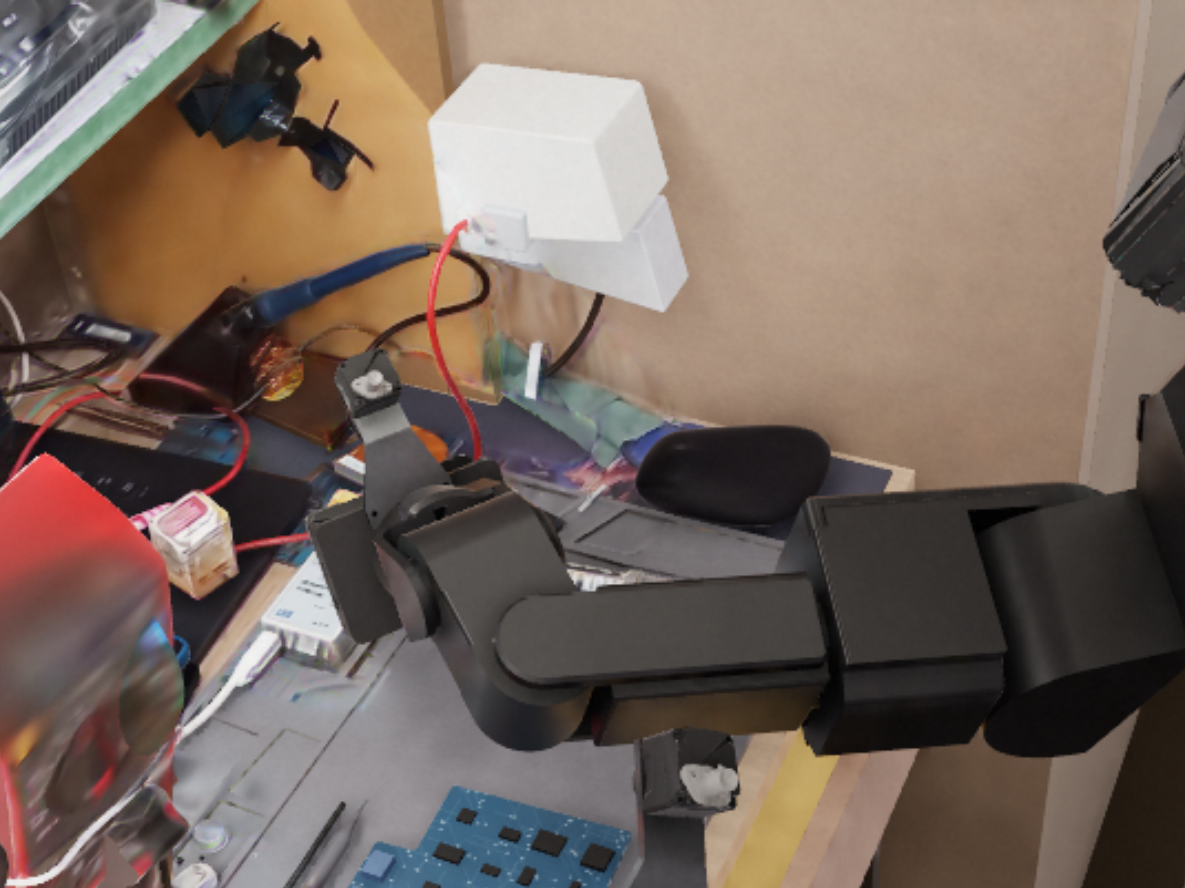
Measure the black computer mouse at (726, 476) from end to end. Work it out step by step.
Real size: about 11.4 cm
Edge pixels: (636, 476), (826, 476)
Apparent size = 826 - 636 = 190 px
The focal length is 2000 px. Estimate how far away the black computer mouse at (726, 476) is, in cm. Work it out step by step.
Distance from the camera = focal length * real size / apparent size = 2000 * 11.4 / 190 = 120.0 cm
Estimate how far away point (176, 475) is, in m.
1.256
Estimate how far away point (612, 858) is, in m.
1.012
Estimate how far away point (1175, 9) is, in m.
1.091
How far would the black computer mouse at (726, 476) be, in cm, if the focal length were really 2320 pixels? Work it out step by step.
Distance from the camera = focal length * real size / apparent size = 2320 * 11.4 / 190 = 139.2 cm
